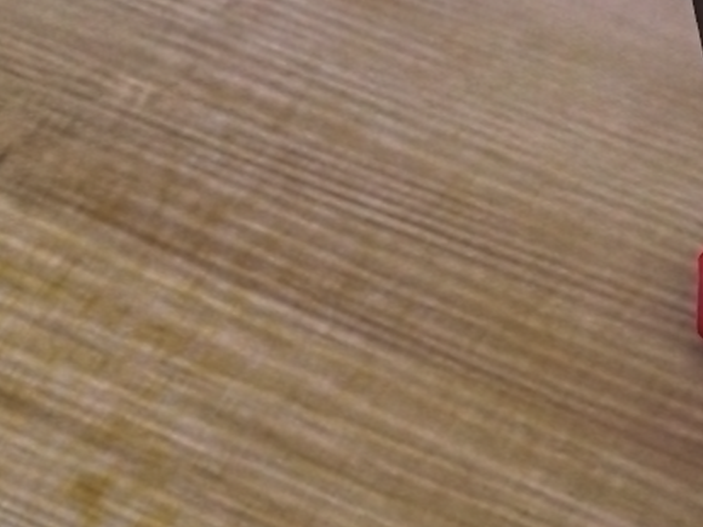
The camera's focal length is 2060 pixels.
(1) what depth is the spot at (240,429) at
Answer in millimeters. Number only.
Solution: 417
(2) The spot at (385,157): less than 830 mm from camera? Write 1 for yes and 0 for no.
Solution: 1
(3) From the spot at (371,181), how far is the spot at (421,158)? Answer in millimeters. Number only.
Solution: 12
(4) Please determine how far apart the spot at (385,157) and the spot at (632,303) are. Answer in millimeters. Number only.
Solution: 65
(5) What is the depth value of the spot at (632,303)? Answer in millimeters. Number only.
Solution: 420
(6) what's the real distance the spot at (433,194) to the spot at (615,495)
Answer in millimeters. Number only.
Solution: 81
(7) I'd like the distance from the camera to the spot at (615,495). Answer in millimeters. Number only.
Solution: 398
(8) How much distance separates the camera from the spot at (433,194)? Answer in millimeters. Number only.
Solution: 441
